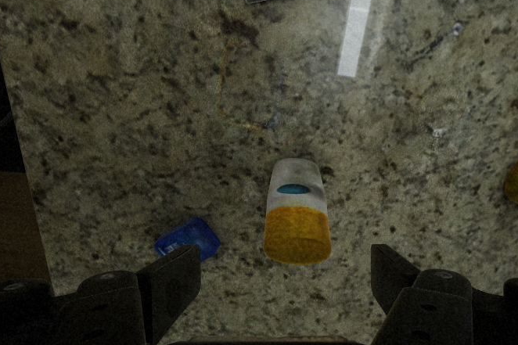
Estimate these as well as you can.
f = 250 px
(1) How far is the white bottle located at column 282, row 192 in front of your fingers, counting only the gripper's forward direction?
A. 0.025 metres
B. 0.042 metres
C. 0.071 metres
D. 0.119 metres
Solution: B
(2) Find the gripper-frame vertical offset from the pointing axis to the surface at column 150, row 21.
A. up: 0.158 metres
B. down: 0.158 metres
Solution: A
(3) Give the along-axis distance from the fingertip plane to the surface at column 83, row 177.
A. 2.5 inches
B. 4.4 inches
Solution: B
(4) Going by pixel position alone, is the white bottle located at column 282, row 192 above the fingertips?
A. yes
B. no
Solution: A
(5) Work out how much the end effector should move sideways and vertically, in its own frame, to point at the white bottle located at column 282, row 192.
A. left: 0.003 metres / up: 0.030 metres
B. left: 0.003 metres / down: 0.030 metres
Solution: A
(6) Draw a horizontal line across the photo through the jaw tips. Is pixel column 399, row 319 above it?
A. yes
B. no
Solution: B
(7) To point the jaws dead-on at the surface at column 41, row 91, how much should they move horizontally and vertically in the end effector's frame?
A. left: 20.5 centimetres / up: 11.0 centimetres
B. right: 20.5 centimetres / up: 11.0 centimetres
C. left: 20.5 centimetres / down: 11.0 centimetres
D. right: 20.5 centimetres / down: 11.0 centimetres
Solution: A
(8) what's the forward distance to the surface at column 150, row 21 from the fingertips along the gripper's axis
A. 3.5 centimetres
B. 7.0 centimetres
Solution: B
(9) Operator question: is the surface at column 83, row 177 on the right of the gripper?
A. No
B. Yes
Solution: A
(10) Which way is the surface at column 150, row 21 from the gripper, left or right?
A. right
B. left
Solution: B
